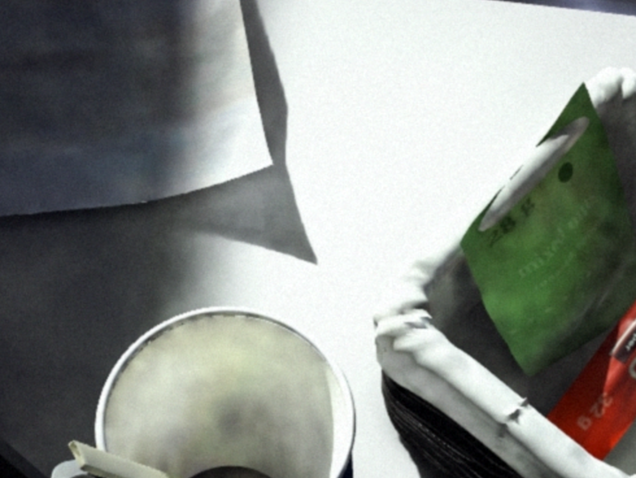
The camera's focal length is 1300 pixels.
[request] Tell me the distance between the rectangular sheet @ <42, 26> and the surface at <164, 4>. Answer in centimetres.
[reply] about 6 cm
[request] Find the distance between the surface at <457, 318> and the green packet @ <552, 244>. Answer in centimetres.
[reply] about 6 cm
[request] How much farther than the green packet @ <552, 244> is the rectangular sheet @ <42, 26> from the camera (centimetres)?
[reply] about 12 cm
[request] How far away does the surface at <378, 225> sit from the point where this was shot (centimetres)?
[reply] about 64 cm
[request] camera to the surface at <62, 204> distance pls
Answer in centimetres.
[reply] about 62 cm
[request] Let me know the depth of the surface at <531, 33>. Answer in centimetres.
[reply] about 72 cm
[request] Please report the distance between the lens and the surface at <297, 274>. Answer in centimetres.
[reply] about 61 cm
